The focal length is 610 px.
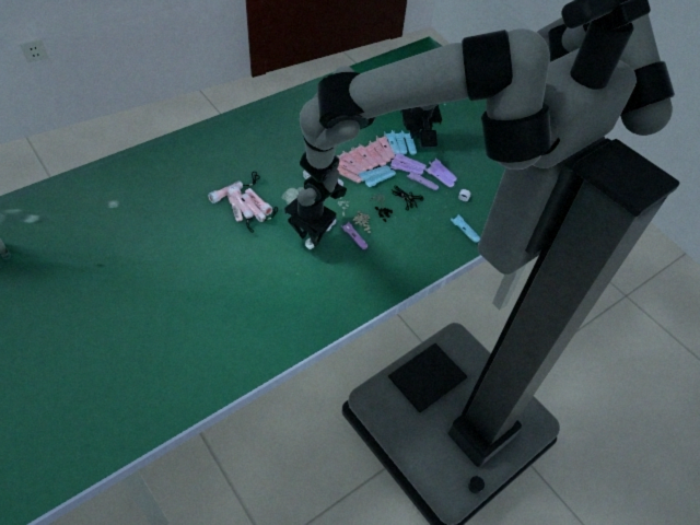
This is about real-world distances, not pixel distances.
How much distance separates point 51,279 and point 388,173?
858 mm

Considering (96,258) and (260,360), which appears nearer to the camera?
(260,360)

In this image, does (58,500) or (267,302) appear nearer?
(58,500)

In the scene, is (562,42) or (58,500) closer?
(58,500)

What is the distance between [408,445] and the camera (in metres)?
1.728

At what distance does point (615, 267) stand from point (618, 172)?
0.211m

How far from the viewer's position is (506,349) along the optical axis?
1.364 m

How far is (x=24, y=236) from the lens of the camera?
55.90 inches

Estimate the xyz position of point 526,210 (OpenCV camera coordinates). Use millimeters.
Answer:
(307, -90, 1060)

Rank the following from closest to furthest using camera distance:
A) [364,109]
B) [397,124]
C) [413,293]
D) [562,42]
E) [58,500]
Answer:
[364,109] < [58,500] < [562,42] < [413,293] < [397,124]

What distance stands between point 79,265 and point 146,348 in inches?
11.14

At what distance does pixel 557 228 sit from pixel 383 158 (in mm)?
673

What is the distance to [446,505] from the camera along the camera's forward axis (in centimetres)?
163.6

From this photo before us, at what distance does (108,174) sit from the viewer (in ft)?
5.123

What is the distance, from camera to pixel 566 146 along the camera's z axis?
0.948 meters

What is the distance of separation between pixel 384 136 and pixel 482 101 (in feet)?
1.200

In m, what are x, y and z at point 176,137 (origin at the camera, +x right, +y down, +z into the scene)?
(-0.474, -0.342, 1.665)

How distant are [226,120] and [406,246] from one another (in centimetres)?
65.2

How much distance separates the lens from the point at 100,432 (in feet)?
3.757

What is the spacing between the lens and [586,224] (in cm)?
100.9

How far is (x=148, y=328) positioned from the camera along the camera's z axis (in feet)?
4.231

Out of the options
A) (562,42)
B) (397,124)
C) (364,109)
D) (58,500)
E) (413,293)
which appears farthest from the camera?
(397,124)

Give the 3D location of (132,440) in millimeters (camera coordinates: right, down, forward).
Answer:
(-406, 333, 1140)
